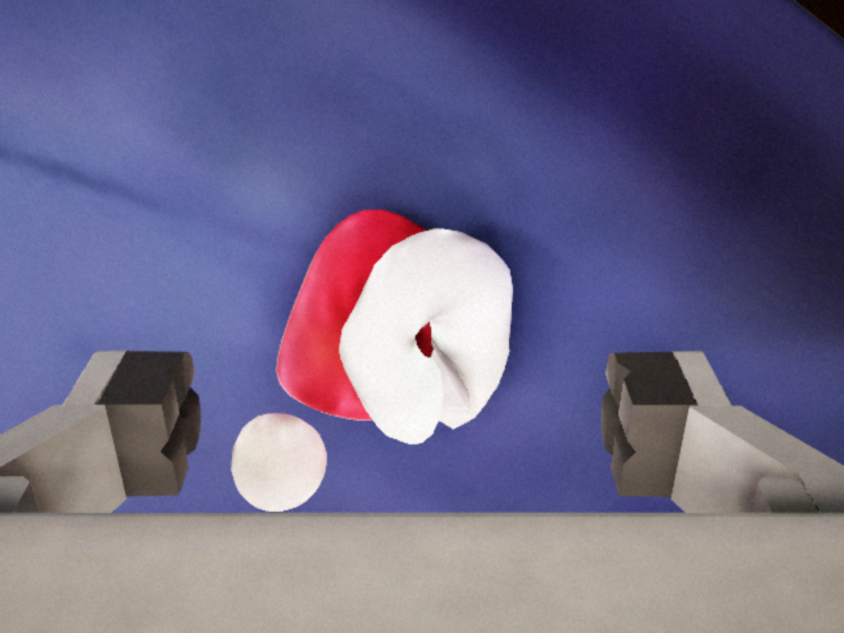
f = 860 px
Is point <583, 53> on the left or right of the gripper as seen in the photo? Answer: right
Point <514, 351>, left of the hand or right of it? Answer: right
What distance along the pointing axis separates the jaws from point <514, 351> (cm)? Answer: 2.9
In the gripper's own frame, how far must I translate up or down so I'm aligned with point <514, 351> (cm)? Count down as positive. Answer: 1.3
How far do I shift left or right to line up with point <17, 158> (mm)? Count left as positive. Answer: 70
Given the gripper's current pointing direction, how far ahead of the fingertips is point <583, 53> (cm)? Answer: 2.9
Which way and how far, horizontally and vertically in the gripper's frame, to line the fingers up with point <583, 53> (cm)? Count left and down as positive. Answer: -3.1, -4.8
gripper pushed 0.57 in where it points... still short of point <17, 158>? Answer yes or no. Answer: Yes.
